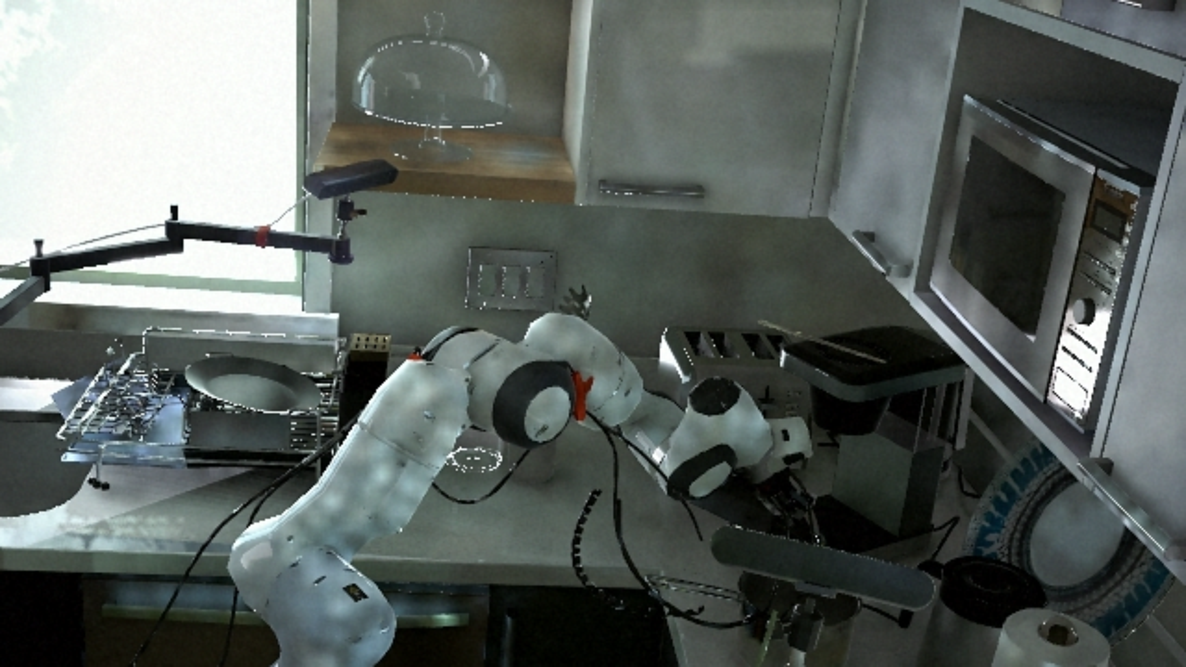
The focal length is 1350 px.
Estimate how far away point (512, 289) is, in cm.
259.5
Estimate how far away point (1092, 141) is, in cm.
148.4
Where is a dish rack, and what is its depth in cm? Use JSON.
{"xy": [215, 432], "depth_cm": 216.7}
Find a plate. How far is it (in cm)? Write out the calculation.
Position in the image: (219, 382)
Edge pixels: (183, 375), (322, 394)
Apparent size = √((322 − 183)² + (394 − 375)²) = 140 px
True size ≈ 23.0 cm
Depth = focal length × true size / apparent size = 1350 × 23.0 / 140 = 221.8 cm
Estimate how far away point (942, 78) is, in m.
1.787
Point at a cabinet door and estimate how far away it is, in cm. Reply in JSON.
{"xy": [907, 93], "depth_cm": 191.7}
